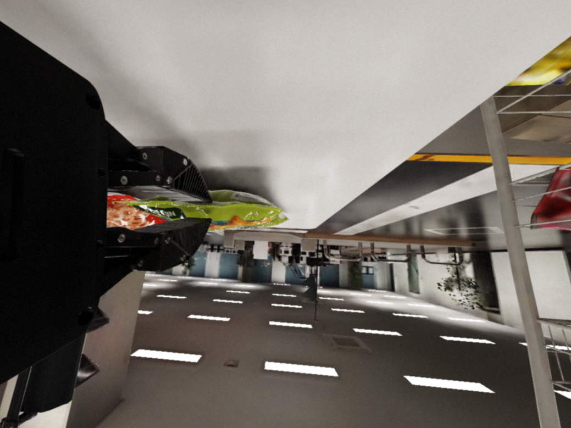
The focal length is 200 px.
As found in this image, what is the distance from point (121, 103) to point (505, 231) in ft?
2.189

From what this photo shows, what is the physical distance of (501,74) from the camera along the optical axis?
110 mm

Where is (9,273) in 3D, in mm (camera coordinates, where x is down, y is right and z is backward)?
(14, -64, -39)

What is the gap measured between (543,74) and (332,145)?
592mm

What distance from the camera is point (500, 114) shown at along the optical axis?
3.062 ft

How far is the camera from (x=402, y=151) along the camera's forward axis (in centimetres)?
18.1

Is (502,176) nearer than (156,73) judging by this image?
No

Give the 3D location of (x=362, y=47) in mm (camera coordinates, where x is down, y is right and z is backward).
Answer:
(-73, 31, -93)

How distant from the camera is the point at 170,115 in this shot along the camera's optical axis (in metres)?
0.130

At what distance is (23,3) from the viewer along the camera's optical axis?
66 mm

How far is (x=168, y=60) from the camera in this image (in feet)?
0.304

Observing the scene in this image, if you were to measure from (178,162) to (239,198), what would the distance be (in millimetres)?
92

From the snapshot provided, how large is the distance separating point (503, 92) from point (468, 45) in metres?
1.213

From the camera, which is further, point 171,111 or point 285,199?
point 285,199

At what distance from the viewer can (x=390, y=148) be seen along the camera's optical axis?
175 millimetres

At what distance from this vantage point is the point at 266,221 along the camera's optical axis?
0.759 ft

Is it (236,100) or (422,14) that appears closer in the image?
(422,14)

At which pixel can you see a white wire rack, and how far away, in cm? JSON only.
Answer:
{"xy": [497, 146], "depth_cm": 50.7}
